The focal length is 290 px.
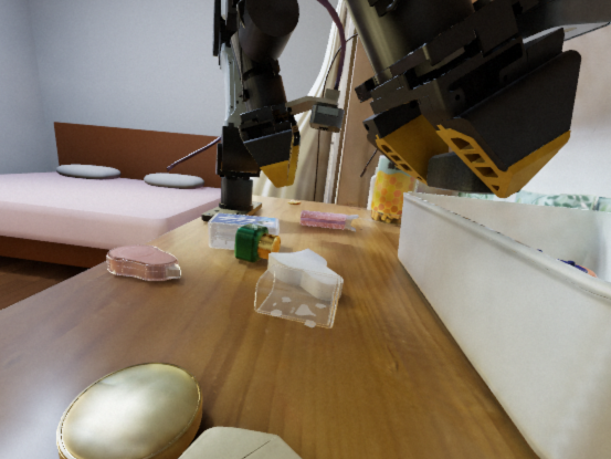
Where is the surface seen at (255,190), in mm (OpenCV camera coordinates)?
(-168, -127, 960)

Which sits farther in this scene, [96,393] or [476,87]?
[476,87]

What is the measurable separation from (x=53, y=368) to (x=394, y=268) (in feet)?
1.108

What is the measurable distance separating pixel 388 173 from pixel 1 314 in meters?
0.599

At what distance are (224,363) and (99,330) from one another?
3.59 inches

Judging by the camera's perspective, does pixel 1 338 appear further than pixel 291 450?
Yes

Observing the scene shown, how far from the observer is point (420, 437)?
139mm

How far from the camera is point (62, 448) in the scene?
97mm

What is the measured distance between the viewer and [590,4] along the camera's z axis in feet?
0.556

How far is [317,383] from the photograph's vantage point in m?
0.164

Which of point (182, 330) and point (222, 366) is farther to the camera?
point (182, 330)

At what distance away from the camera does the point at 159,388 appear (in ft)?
0.409

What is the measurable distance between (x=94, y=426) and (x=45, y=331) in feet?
0.370

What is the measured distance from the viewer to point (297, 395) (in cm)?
15.3

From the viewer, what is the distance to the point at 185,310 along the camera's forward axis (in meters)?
0.220

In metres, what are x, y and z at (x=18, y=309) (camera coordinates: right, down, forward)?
(-0.207, 0.057, 0.194)

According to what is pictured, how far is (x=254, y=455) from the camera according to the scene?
0.098m
